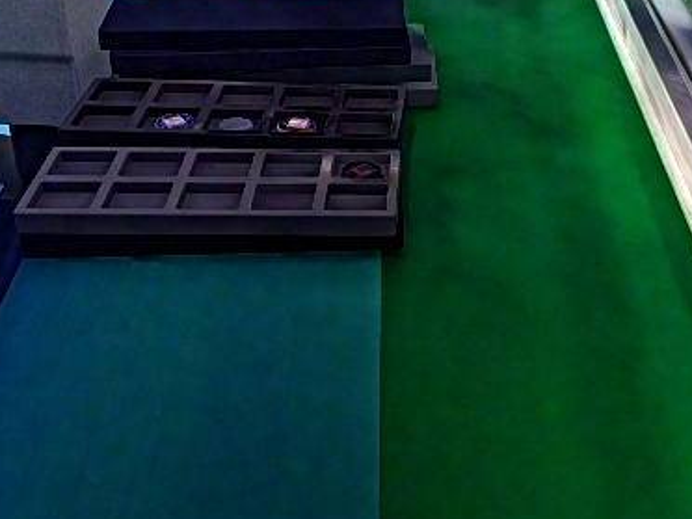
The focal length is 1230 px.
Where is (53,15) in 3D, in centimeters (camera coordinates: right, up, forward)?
(-43.5, 36.5, 189.1)

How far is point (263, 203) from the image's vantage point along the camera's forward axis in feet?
4.26

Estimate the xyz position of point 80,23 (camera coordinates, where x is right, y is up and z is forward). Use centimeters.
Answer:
(-40.8, 36.6, 195.2)

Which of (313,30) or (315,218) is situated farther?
(313,30)

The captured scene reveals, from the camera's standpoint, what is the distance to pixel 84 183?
4.345 feet

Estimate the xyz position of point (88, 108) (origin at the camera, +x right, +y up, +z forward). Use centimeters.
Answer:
(-30.3, 17.9, 149.4)

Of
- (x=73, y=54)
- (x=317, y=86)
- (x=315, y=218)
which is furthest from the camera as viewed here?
(x=73, y=54)

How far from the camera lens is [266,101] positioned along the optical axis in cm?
151.9

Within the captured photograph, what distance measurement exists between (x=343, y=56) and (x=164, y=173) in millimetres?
322

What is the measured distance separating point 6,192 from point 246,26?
780 mm

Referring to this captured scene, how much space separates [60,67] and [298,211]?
2.728ft

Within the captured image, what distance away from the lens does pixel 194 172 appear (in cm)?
135.9

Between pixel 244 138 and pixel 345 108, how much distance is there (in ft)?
0.43

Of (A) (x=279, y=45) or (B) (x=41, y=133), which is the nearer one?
(A) (x=279, y=45)

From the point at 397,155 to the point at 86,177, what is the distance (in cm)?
32.9

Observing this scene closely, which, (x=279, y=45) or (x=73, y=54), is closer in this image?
(x=279, y=45)

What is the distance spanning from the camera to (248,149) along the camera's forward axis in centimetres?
137.6

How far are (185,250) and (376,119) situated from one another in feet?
1.00

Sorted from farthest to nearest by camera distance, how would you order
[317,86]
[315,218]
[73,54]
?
[73,54] → [317,86] → [315,218]

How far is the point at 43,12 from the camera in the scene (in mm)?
1891

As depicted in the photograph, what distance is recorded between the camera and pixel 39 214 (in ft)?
4.16

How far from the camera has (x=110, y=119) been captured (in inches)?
58.43

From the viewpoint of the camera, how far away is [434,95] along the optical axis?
1.57 metres
